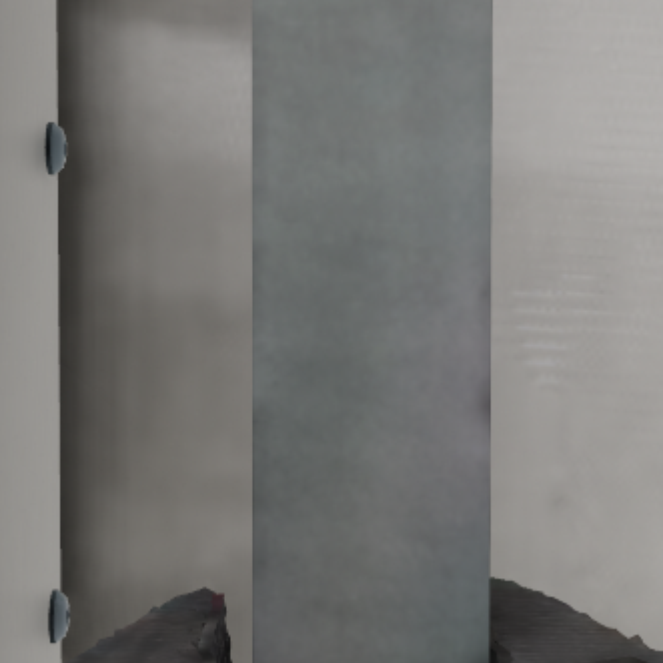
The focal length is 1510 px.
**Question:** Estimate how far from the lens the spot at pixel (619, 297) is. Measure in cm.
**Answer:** 18.0

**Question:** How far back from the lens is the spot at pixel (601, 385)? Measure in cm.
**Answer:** 18.1

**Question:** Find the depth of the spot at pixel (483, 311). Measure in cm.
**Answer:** 9.2

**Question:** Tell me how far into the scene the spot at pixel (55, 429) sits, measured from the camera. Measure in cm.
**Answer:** 16.3

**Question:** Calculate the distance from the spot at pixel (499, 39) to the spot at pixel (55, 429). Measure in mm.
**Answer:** 68

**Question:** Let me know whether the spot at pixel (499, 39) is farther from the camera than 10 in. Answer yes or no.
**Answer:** No.

